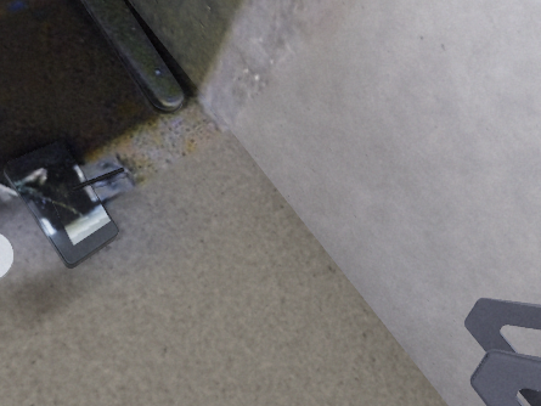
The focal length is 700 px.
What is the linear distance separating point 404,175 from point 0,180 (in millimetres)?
724

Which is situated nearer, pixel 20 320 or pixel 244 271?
pixel 20 320

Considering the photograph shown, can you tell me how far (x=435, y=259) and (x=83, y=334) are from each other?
621mm

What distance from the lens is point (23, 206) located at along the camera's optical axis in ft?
4.235

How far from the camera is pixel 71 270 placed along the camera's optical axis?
1271 millimetres

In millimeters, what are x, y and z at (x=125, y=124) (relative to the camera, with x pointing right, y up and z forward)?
(-284, 154, 1407)

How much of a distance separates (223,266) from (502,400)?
3.722 feet

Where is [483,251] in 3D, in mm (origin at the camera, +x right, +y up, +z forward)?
(324, -73, 1046)

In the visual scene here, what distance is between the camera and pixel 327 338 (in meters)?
1.356

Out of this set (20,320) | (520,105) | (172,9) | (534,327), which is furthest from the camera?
(172,9)

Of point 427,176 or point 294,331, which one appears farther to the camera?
point 294,331

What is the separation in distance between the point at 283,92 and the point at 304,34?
153mm

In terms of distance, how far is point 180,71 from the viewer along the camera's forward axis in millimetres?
1487

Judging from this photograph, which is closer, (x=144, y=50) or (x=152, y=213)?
(x=152, y=213)

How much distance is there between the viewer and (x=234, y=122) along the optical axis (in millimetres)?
1439

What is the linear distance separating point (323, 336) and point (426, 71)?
2.007 feet

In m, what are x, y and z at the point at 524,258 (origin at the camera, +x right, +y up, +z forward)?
(0.365, -0.079, 0.983)

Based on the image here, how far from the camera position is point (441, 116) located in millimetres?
965

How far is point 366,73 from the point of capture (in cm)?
104.2

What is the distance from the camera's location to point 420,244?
3.818 ft

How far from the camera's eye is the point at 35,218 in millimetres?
1263

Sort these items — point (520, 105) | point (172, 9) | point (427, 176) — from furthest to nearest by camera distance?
point (172, 9)
point (427, 176)
point (520, 105)

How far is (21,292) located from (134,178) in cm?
29.5
